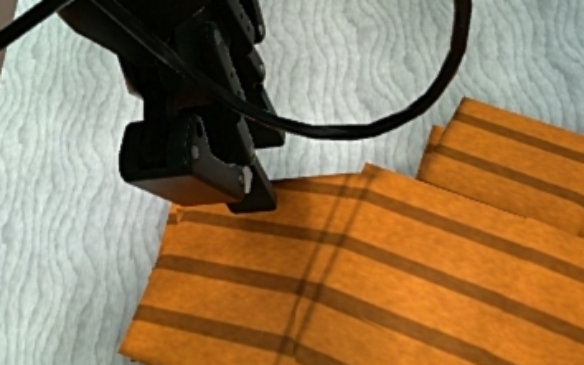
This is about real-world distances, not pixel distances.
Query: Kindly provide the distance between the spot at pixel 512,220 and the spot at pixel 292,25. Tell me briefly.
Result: I get 7.5 in.
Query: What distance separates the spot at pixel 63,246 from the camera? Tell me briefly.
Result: Roughly 17.2 in from the viewpoint.
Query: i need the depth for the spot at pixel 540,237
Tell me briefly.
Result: Looks like 15.5 in.
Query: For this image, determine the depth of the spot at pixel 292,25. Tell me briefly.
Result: 20.7 in.
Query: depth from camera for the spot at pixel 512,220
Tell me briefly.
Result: Its depth is about 15.8 in.
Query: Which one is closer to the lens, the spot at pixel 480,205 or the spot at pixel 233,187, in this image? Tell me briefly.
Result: The spot at pixel 233,187 is closer.
